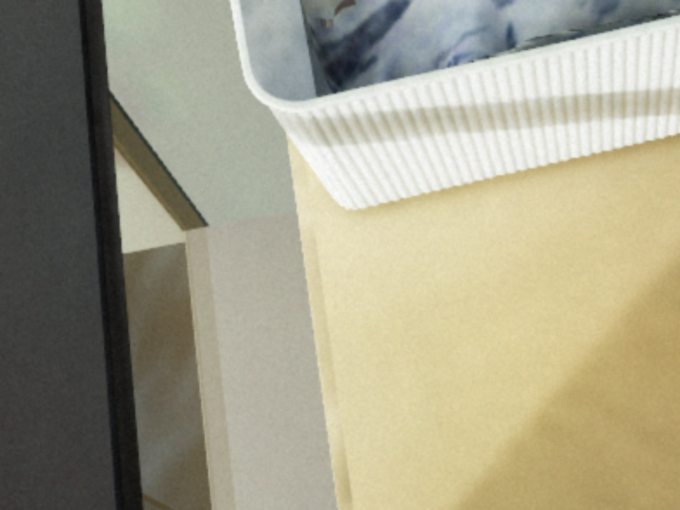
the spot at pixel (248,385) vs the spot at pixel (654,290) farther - The spot at pixel (248,385)
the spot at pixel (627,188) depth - 33 in
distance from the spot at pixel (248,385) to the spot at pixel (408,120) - 35 in
